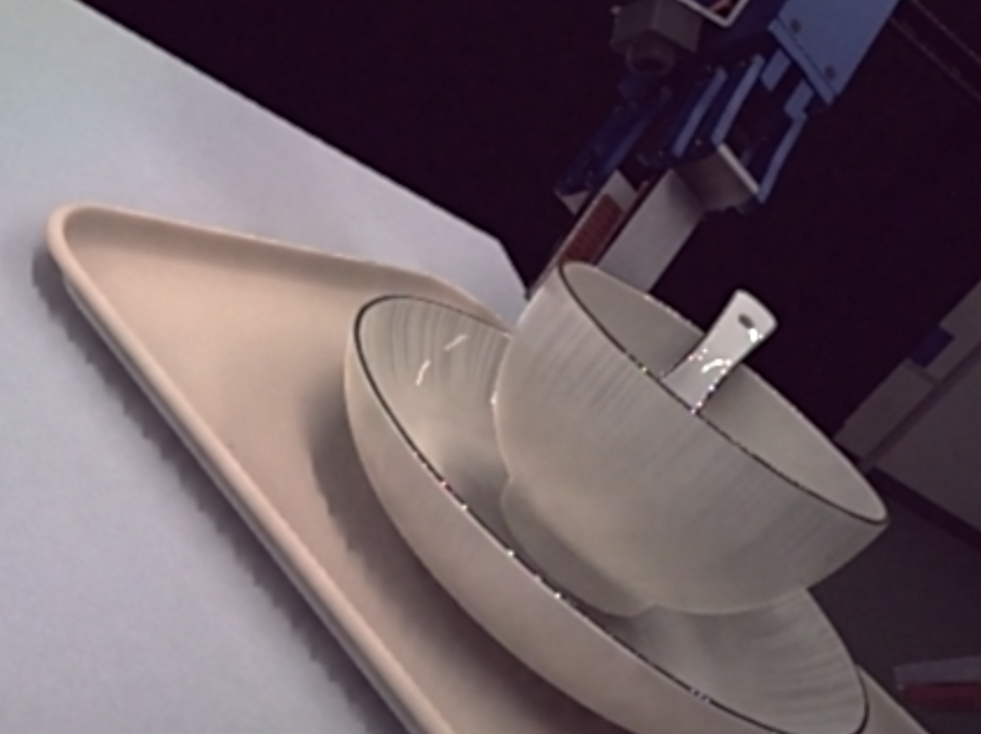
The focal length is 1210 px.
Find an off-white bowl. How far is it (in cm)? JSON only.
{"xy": [634, 450], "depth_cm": 30.4}
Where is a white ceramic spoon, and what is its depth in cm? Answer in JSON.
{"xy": [704, 362], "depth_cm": 39.0}
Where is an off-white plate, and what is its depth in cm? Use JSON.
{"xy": [746, 709], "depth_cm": 34.6}
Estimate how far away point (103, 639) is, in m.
0.231
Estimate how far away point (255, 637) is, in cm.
26.1
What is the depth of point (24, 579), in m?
0.231
